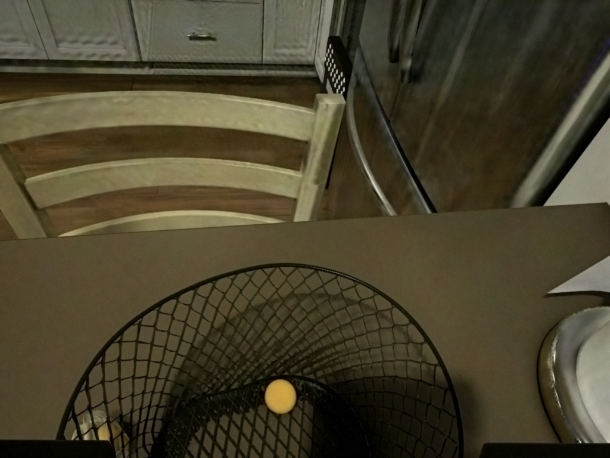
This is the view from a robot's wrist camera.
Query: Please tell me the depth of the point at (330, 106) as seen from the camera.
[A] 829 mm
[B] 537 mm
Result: B
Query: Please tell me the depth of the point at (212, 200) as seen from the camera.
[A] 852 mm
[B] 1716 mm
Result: B
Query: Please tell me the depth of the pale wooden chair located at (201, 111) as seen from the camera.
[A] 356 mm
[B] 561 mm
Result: B
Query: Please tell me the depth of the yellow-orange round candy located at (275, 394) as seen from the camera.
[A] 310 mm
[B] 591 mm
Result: A
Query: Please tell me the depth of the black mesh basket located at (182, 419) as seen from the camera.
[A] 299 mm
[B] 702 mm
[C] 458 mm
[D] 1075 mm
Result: A
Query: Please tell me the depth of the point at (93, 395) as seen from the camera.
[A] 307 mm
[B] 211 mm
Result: A
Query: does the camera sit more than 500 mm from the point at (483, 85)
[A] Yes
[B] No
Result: A
